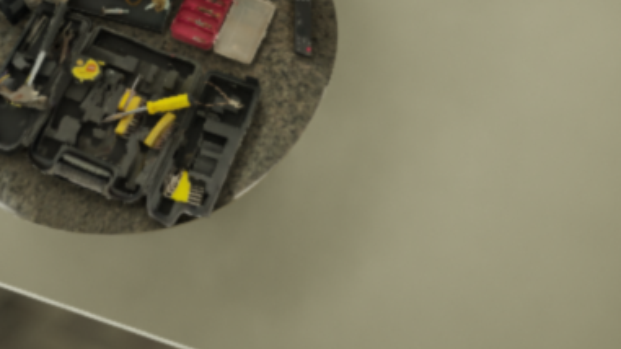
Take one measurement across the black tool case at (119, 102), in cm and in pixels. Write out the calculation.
True size ≈ 35.9 cm
Endpoints: (82, 189), (145, 42)
Size in pixels = √((145 − 82)² + (189 − 42)²) = 160 px
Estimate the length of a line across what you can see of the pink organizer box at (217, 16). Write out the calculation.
True size ≈ 20.4 cm
Endpoints: (182, 1), (263, 37)
Size in pixels = √((263 − 182)² + (37 − 1)²) = 89 px
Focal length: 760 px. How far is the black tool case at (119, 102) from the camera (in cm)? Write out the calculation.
Distance from the camera = focal length × true size / size in pixels = 760 × 35.9 / 160 = 170.5 cm
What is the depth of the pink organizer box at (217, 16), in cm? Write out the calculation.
Distance from the camera = focal length × true size / size in pixels = 760 × 20.4 / 89 = 174.2 cm
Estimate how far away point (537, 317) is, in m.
2.390
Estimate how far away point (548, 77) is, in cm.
268.9
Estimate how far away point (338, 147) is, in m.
2.503
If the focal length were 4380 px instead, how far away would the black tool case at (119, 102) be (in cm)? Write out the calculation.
Distance from the camera = focal length × true size / size in pixels = 4380 × 35.9 / 160 = 982.8 cm
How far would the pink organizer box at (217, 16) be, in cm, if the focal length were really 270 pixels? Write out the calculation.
Distance from the camera = focal length × true size / size in pixels = 270 × 20.4 / 89 = 61.9 cm
